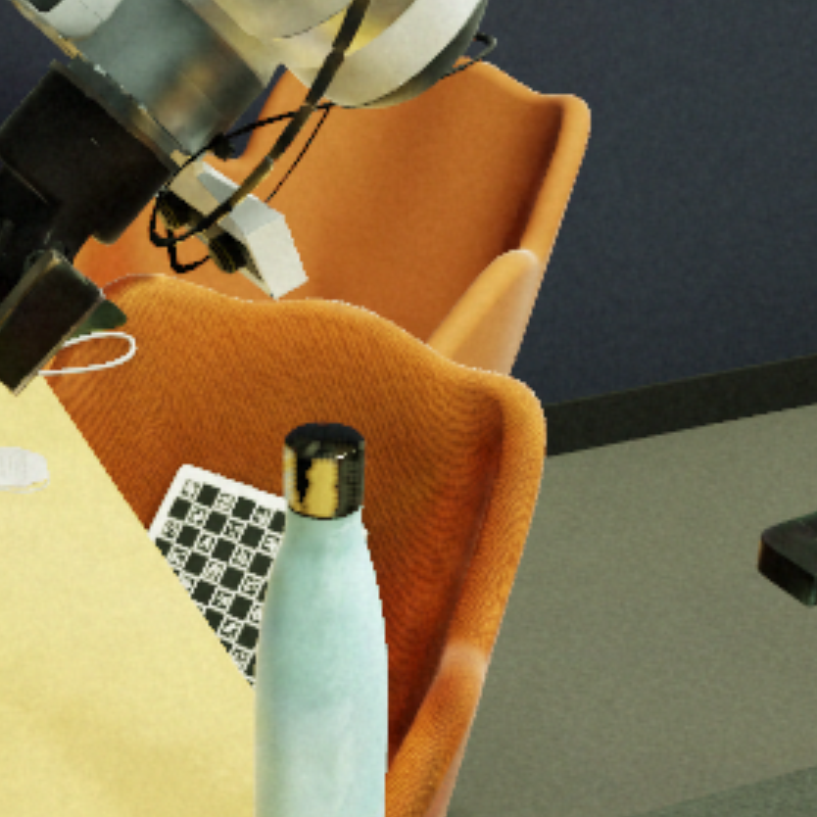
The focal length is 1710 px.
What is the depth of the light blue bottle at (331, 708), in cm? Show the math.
True size: about 6.7 cm
Edge pixels: (252, 708), (387, 708)
Apparent size = 387 - 252 = 135 px
Distance = focal length * true size / apparent size = 1710 * 6.7 / 135 = 84.9 cm
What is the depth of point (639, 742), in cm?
220.2
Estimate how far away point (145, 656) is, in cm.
110.2
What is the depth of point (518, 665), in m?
2.361
